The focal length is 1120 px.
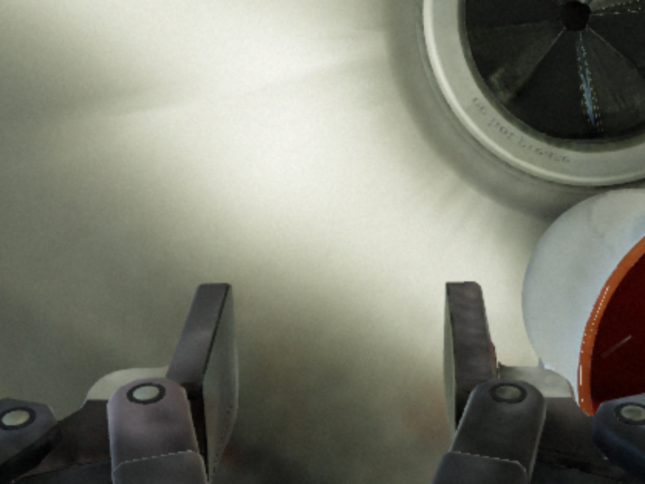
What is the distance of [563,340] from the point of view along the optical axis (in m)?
0.284

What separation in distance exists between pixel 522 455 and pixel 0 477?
73mm

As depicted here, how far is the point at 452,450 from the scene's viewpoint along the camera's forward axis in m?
0.156

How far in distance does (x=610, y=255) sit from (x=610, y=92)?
135 millimetres

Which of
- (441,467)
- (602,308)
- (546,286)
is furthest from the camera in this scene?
(546,286)

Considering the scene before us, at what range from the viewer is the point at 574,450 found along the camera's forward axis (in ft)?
0.537

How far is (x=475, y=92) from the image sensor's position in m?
0.363

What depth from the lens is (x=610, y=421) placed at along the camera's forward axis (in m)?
0.161

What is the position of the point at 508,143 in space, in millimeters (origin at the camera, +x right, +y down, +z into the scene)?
(61, -33, 366)

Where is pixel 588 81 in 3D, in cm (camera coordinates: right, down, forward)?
(9.4, -5.7, 39.0)

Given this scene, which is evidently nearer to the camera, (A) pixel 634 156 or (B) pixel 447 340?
(B) pixel 447 340

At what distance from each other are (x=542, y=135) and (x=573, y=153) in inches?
0.48

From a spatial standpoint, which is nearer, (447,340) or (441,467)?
(441,467)

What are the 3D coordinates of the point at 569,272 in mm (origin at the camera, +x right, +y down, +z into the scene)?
(68, 8, 303)

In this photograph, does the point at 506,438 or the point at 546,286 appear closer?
the point at 506,438

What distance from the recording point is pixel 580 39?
0.389 meters

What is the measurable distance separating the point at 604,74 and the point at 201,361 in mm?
249

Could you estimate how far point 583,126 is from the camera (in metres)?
0.393

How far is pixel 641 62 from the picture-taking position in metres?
0.391

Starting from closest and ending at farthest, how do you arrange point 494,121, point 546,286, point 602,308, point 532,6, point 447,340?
point 447,340 → point 602,308 → point 546,286 → point 494,121 → point 532,6

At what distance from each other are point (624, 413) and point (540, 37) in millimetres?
248

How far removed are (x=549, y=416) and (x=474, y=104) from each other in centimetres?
20.5

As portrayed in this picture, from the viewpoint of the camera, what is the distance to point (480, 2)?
0.386m
